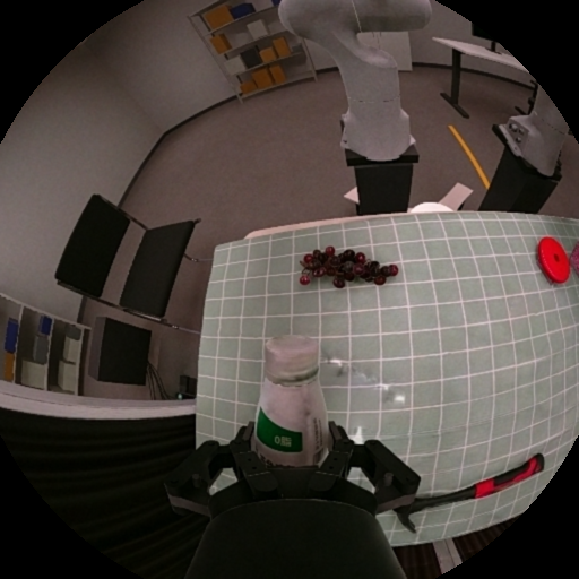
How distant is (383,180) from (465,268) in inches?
11.38

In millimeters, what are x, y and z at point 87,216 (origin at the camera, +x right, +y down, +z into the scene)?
(-1015, -367, 752)

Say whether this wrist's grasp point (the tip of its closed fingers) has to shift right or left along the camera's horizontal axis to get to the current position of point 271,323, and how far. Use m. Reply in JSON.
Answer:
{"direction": "left", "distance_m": 0.032}

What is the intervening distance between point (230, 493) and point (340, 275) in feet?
1.093

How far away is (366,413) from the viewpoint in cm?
27.7

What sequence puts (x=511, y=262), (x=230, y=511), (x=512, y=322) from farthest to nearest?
(x=511, y=262), (x=512, y=322), (x=230, y=511)

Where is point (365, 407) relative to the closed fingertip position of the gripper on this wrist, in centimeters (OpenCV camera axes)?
(10.9, 4.7, 11.2)

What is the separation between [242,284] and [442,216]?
0.407 meters

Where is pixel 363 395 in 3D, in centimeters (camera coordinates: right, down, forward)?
(10.8, 15.4, 28.9)

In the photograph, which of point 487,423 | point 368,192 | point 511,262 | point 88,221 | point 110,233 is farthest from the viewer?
point 110,233

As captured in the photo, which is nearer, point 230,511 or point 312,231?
point 230,511

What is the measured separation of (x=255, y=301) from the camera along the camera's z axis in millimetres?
402

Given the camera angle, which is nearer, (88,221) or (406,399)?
(406,399)

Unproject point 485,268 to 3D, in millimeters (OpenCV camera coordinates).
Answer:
(337, -36, 278)

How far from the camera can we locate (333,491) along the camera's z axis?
0.076m

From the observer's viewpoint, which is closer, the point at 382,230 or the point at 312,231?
the point at 382,230

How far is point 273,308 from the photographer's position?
38.5 centimetres

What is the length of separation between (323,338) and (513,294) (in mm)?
351

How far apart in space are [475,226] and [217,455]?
494mm

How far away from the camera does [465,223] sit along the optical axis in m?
0.312

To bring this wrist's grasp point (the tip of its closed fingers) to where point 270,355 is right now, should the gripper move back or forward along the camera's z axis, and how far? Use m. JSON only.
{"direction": "back", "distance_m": 0.032}

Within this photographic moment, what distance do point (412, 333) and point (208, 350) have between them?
14.13 inches

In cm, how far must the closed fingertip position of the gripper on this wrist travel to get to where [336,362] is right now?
16.7

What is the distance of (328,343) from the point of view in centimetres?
33.3

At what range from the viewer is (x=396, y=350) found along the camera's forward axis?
29.5 cm

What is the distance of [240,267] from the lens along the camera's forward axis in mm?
440

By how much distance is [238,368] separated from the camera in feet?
1.205
